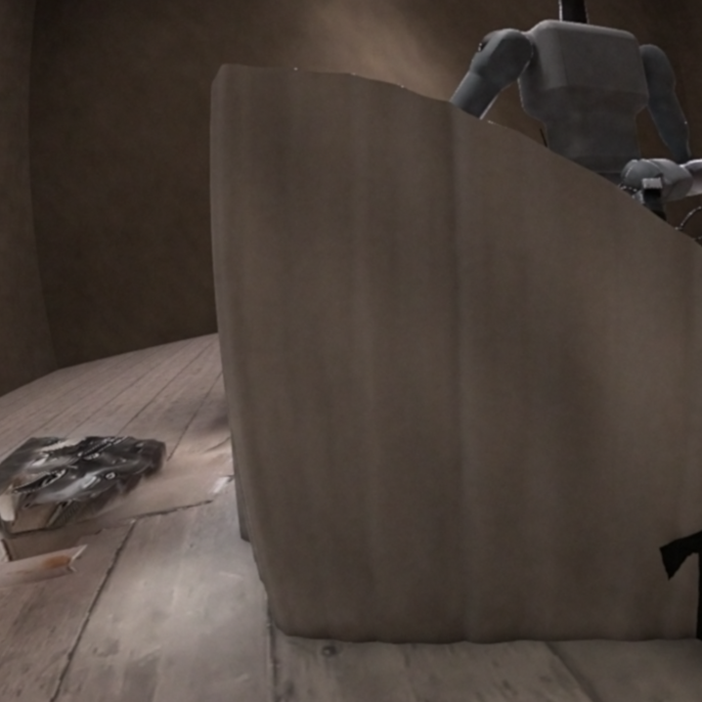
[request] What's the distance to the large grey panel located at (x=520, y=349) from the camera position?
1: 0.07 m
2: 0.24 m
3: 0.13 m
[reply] 2: 0.24 m
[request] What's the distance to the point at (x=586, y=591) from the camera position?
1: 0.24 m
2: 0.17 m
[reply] 1: 0.24 m
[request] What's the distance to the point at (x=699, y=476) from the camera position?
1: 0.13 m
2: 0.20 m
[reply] 2: 0.20 m
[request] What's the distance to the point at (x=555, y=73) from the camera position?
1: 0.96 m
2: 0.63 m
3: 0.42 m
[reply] 1: 0.96 m
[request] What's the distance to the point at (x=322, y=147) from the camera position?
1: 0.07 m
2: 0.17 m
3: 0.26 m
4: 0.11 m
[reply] 3: 0.26 m
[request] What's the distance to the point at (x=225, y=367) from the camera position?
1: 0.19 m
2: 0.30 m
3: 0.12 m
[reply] 2: 0.30 m
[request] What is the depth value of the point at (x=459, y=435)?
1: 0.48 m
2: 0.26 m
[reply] 2: 0.26 m
